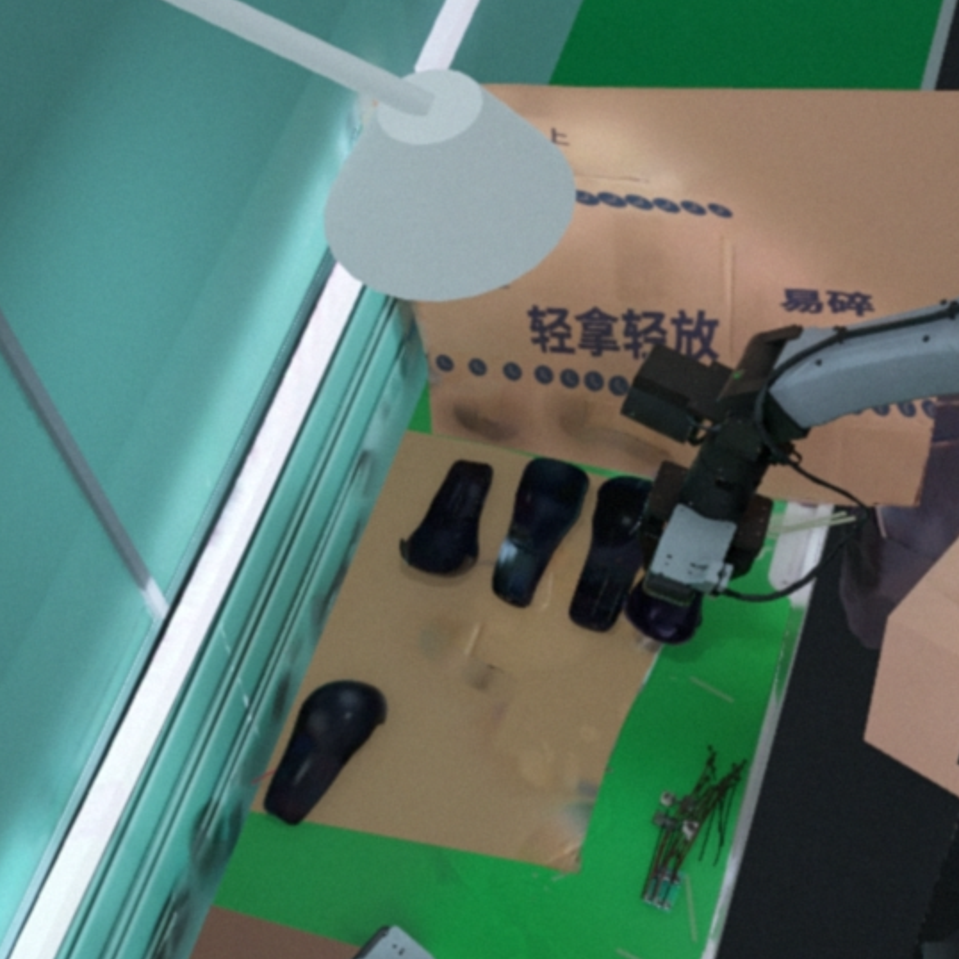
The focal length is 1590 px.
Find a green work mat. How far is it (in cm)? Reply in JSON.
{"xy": [441, 888], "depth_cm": 134.0}
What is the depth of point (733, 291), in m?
1.33
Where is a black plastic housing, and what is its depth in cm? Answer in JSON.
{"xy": [546, 483], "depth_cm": 151.3}
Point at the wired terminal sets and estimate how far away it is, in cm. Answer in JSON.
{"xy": [658, 899], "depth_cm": 129.3}
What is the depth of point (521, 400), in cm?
150.6
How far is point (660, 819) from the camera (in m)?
1.32
